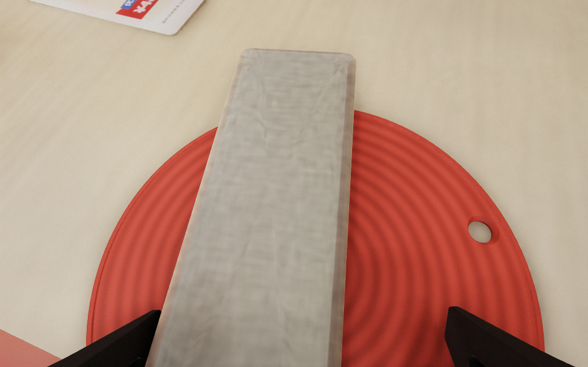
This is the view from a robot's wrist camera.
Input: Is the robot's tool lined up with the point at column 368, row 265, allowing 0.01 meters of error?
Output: no
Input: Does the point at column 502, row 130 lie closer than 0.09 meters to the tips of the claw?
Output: no
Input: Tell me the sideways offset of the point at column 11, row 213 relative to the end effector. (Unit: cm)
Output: left by 14.3 centimeters
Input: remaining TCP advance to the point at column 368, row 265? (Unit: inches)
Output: 0.9 inches
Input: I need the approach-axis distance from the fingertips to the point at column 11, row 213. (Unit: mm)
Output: 45 millimeters
